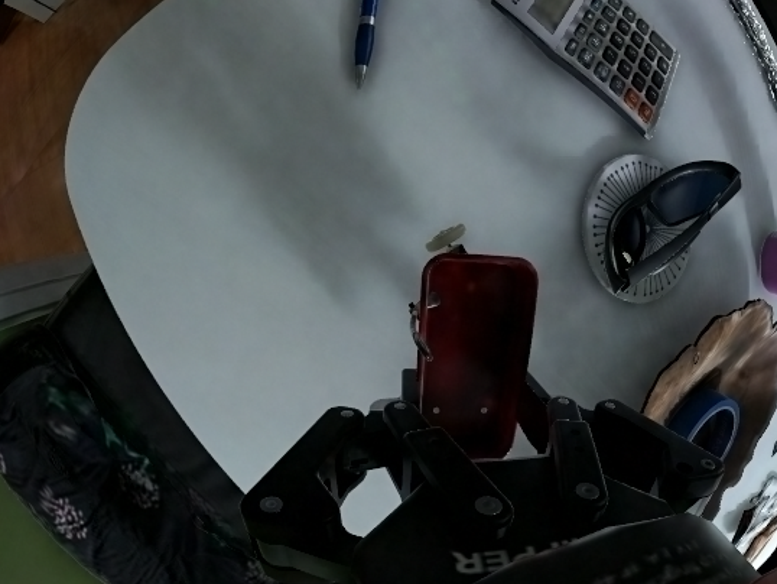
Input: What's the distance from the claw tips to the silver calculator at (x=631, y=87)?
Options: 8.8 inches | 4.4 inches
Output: 8.8 inches
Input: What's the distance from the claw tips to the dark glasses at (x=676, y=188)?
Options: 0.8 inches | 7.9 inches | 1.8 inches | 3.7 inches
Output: 7.9 inches
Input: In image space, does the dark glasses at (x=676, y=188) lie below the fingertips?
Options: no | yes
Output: no
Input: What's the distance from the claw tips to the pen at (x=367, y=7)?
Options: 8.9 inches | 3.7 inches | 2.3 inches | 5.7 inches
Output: 8.9 inches
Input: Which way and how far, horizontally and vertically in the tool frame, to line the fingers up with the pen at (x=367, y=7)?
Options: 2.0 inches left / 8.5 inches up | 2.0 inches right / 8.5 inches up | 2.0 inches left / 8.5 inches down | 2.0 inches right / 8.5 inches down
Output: 2.0 inches left / 8.5 inches up
